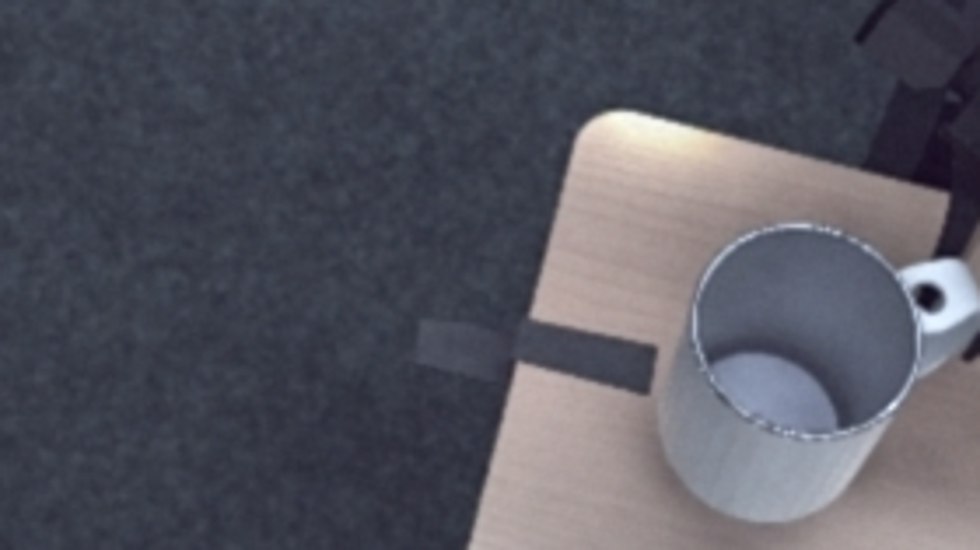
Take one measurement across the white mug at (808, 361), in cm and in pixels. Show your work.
Actual size ≈ 8.6 cm
Edges: (703, 270), (885, 427)
Size in the image = √((885 - 703)² + (427 - 270)²) = 240 px
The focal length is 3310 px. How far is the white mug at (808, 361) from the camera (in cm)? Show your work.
Distance = focal length · actual size / size in the image = 3310 · 8.6 / 240 = 118.6 cm
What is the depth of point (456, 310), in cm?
206.2
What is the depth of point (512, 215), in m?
2.095
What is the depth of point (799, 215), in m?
1.360
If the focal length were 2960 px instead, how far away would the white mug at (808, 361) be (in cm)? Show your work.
Distance = focal length · actual size / size in the image = 2960 · 8.6 / 240 = 106.1 cm
